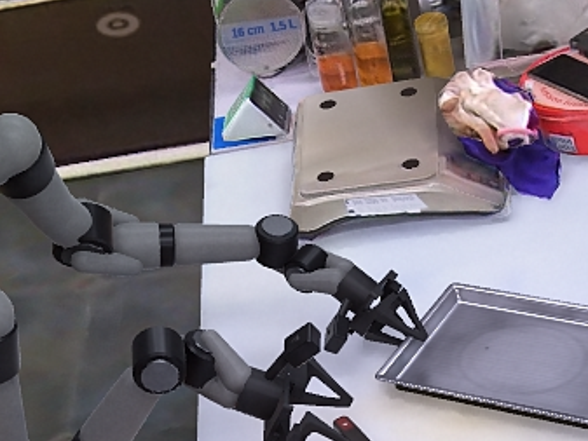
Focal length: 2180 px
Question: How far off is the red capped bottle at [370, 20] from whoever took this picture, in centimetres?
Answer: 375 centimetres

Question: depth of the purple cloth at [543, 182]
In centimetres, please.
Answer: 345 centimetres

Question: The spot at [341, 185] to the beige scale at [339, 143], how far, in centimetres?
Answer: 13 centimetres

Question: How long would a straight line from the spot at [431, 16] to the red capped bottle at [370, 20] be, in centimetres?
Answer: 11 centimetres

